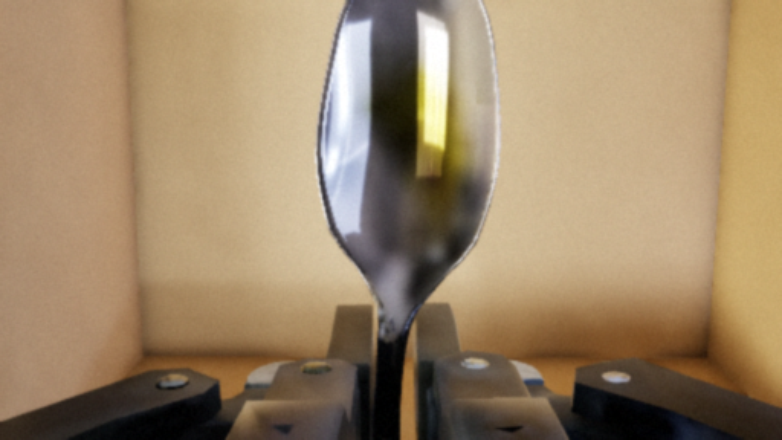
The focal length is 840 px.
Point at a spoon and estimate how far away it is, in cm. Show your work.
Position in the image: (433, 130)
Edges: (325, 220), (485, 220)
Span in the image = 485 - 325 = 160 px
True span ~ 2.6 cm
Depth = focal length * true span / span in the image = 840 * 2.6 / 160 = 13.7 cm
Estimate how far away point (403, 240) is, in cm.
14.2
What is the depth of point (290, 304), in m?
0.519
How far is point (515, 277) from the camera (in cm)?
51.6
